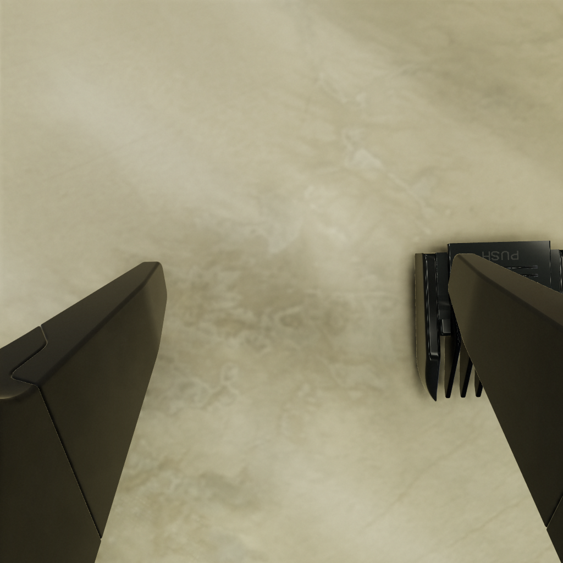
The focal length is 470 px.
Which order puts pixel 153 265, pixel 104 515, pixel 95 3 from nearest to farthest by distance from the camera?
pixel 104 515 < pixel 153 265 < pixel 95 3

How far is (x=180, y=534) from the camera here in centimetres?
16.2

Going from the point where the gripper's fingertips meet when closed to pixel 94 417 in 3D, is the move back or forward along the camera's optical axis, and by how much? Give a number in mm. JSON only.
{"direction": "back", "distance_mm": 36}

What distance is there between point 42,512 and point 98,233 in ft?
0.354

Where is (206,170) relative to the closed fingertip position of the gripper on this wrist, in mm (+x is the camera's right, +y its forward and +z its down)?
(-31, 44, -36)

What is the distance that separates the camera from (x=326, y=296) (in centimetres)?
16.0

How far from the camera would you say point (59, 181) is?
15.7cm

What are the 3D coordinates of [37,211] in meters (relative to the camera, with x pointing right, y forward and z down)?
(-0.081, 0.157, -0.023)

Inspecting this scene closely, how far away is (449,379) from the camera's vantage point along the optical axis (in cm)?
15.2

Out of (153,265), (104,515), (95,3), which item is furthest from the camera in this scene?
(95,3)

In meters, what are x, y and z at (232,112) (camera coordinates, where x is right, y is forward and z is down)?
(-0.016, 0.157, -0.056)

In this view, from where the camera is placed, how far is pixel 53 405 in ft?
0.217

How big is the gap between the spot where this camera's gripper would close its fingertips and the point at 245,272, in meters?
0.049

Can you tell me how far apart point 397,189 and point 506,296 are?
0.258ft

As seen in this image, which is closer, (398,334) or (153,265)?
(153,265)

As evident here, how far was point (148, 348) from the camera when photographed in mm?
99

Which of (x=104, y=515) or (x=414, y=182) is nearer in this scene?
(x=104, y=515)

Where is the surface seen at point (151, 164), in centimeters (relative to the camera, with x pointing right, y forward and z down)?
(-4.3, 15.7, -3.9)

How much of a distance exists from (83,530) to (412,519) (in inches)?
4.89

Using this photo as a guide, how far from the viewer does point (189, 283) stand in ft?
0.521

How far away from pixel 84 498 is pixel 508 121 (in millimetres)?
163

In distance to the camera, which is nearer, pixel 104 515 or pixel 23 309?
pixel 104 515

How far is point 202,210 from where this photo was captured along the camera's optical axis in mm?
158

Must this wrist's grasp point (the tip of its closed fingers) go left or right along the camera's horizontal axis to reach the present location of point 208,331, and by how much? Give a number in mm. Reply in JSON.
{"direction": "left", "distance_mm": 31}

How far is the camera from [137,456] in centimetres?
16.1

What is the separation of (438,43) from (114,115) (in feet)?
0.363

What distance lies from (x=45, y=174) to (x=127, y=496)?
112 millimetres
